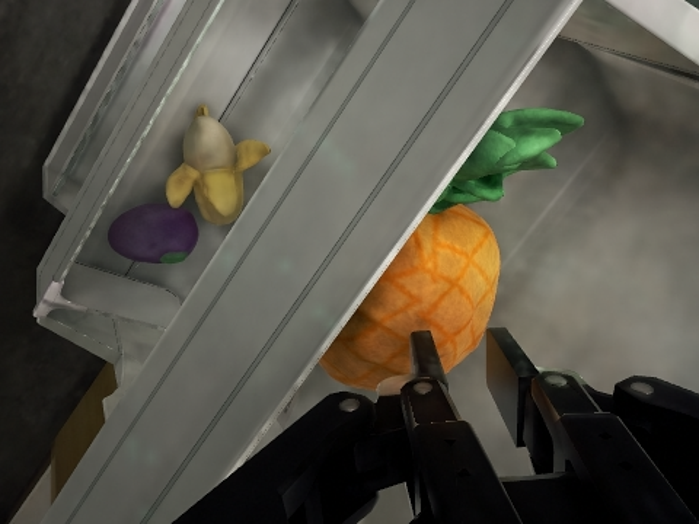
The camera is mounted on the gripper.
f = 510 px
Question: How far from the camera would you say the purple eggplant plush toy located at 162,229 is?
Answer: around 506mm

Question: Where along the depth axis is the banana plush toy located at 208,168, counting from the camera?
Answer: around 501mm

Question: What's the as-the-crow-flies distance from the banana plush toy located at 208,168 to the spot at 488,376?
Answer: around 402mm

Question: Next: depth of the spot at 29,253 minus depth of the spot at 488,376.
Answer: around 888mm

Question: Where along the depth axis is the spot at 450,72, counting from the camera?
Answer: around 162mm

Question: Do you think the spot at 152,406 or the spot at 497,227 is closer to the camera?
Answer: the spot at 152,406

Question: How long would a straight line from the spot at 450,72 to the purple eggplant plush toy located at 162,229 be?
Answer: around 407mm

